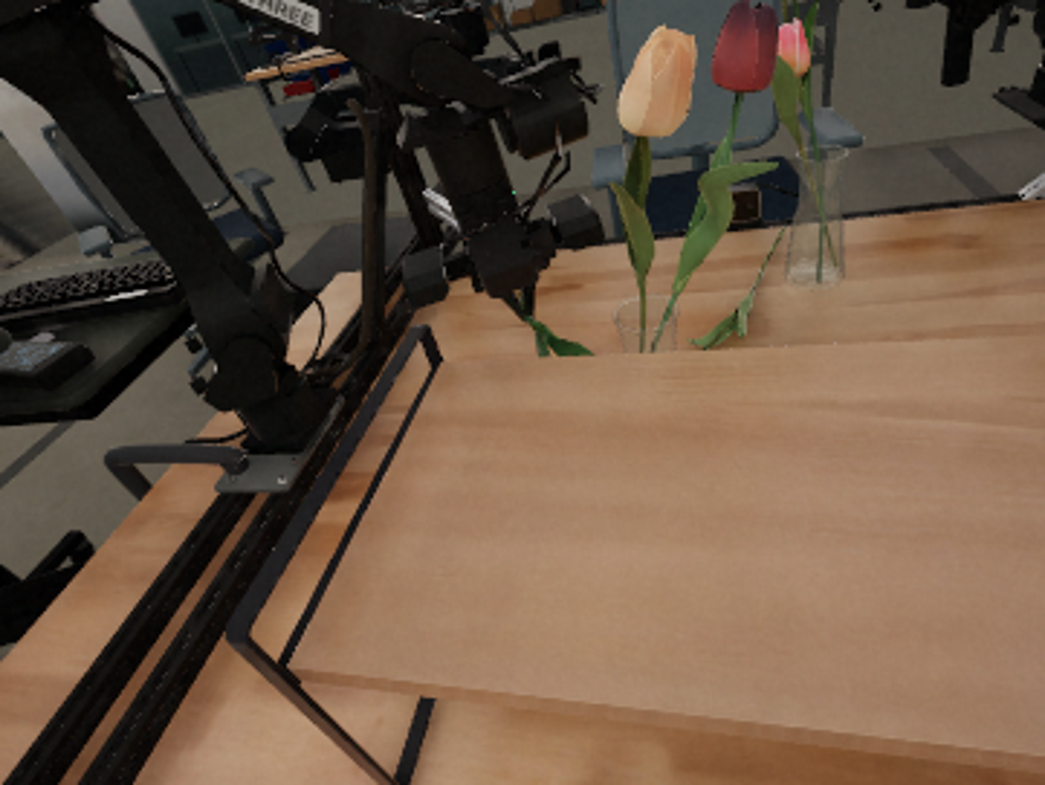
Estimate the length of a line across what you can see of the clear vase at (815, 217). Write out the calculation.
Actual size ≈ 13.4 cm
Edges: (814, 291), (817, 162)
Size in pixels = √((817 − 814)² + (291 − 162)²) = 129 px
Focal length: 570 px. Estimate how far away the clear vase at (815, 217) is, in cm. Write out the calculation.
Depth = focal length × actual size ÷ size in pixels = 570 × 13.4 ÷ 129 = 59.2 cm
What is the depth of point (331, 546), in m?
0.460
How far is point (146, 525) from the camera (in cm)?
52.2
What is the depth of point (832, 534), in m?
0.229
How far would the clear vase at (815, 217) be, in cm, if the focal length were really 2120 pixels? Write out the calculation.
Depth = focal length × actual size ÷ size in pixels = 2120 × 13.4 ÷ 129 = 220.2 cm
